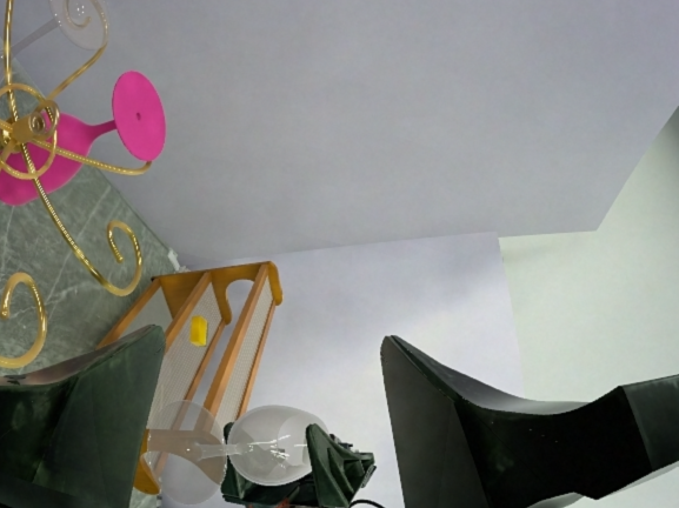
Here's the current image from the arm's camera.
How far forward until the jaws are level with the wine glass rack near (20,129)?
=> Around 0.082 metres.
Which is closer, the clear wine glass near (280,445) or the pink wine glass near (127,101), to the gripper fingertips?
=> The clear wine glass.
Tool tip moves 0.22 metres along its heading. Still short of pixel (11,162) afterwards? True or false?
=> False.
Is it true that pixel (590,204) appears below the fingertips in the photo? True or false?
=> False.
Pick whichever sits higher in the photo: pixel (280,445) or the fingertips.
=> The fingertips.
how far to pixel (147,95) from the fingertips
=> Around 0.240 metres.
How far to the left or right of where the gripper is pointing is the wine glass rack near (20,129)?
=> 0.142 metres left.
